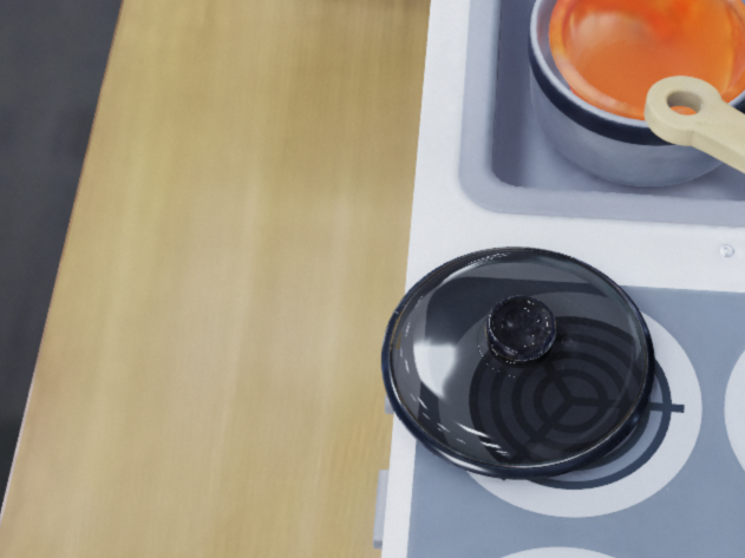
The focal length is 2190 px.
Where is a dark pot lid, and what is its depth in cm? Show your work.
Location: (540, 356)
Endpoints: (381, 363), (654, 363)
Size in the image = 654 - 381 = 273 px
Physical size: about 12.2 cm
Distance from the camera = focal length * physical size / size in the image = 2190 * 12.2 / 273 = 97.9 cm
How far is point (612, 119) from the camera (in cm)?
108.9
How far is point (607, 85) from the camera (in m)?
1.169
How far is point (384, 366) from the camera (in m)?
0.978
